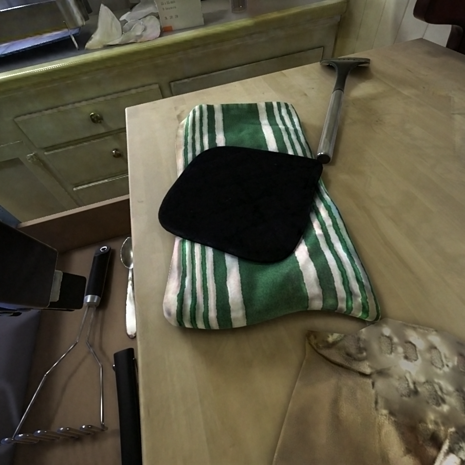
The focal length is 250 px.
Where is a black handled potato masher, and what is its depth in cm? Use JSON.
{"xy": [95, 293], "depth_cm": 43.0}
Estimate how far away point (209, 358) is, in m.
0.207
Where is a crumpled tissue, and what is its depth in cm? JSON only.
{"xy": [110, 26], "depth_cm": 75.1}
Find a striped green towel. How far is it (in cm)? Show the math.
Pixel: (208, 302)
Opposite edges: (170, 322), (355, 247)
Size in the image = sqrt((355 - 170)^2 + (322 - 247)^2) = 200 px
True size: about 16.9 cm
Depth = focal length * true size / size in the image = 250 * 16.9 / 200 = 21.1 cm
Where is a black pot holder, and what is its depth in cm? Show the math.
Pixel: (211, 196)
Opposite edges: (176, 179), (309, 217)
Size in the image = sqrt((309 - 176)^2 + (217 - 179)^2) = 138 px
True size: about 16.4 cm
Depth = focal length * true size / size in the image = 250 * 16.4 / 138 = 29.7 cm
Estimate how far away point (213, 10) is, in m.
0.890
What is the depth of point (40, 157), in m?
0.914
